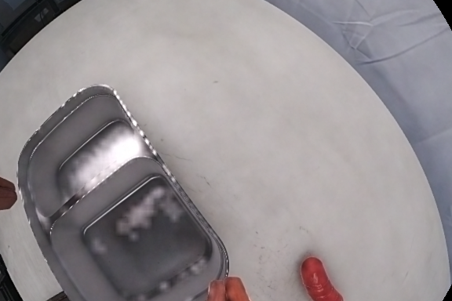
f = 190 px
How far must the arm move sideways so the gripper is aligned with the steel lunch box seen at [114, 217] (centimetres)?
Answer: 10.8 cm left
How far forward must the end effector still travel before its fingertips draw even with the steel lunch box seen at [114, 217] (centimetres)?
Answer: 9.8 cm
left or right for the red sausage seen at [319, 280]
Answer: Right
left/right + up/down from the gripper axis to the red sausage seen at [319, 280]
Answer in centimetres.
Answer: 10.5 cm right; 6.6 cm down
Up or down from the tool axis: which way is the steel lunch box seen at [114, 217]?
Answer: Down
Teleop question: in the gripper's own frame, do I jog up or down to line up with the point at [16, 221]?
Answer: Down
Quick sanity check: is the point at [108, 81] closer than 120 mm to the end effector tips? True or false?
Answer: False
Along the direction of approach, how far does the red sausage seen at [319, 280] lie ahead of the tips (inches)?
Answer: 2.0 in
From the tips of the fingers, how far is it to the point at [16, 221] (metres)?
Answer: 0.320 m
